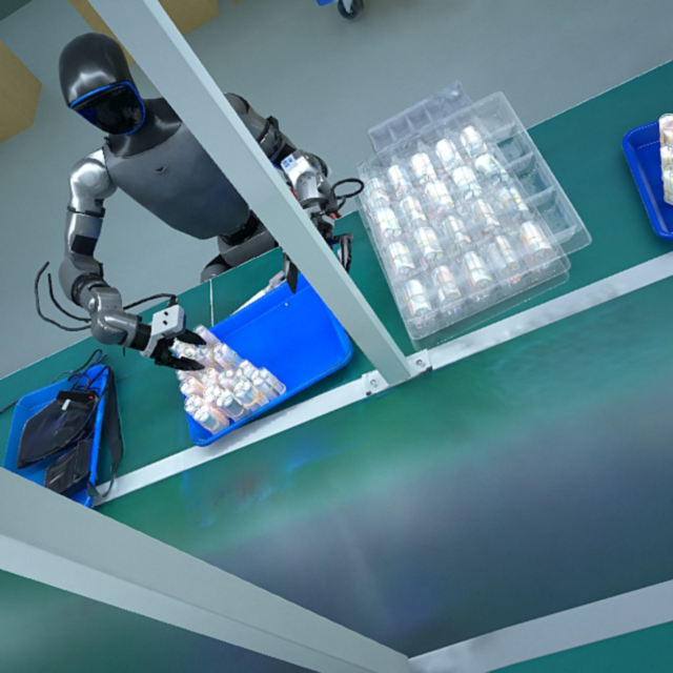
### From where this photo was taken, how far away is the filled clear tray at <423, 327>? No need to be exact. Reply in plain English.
Roughly 107cm from the viewpoint.

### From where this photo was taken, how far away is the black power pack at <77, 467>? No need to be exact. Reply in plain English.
Roughly 125cm from the viewpoint.

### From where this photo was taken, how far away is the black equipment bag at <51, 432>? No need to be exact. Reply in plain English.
Roughly 135cm from the viewpoint.

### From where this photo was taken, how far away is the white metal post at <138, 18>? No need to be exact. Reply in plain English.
Roughly 58cm from the viewpoint.

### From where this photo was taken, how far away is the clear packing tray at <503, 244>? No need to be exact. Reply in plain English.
Roughly 103cm from the viewpoint.

